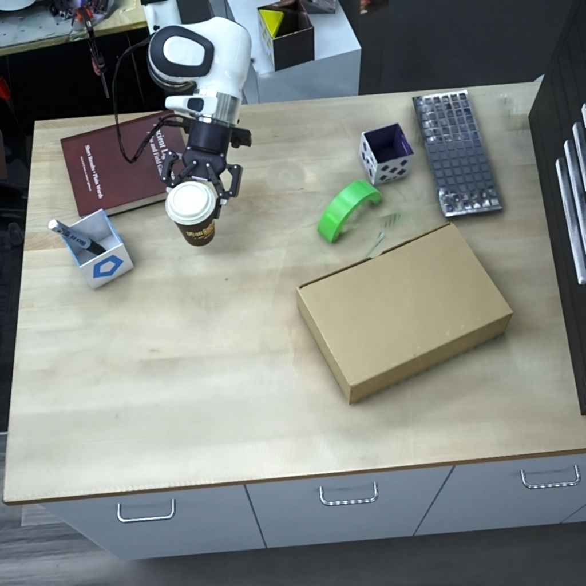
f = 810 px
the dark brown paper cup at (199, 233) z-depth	4.9ft
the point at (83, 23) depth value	6.1ft
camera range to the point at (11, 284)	8.4ft
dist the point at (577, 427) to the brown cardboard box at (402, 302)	1.2ft
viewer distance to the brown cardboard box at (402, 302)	4.7ft
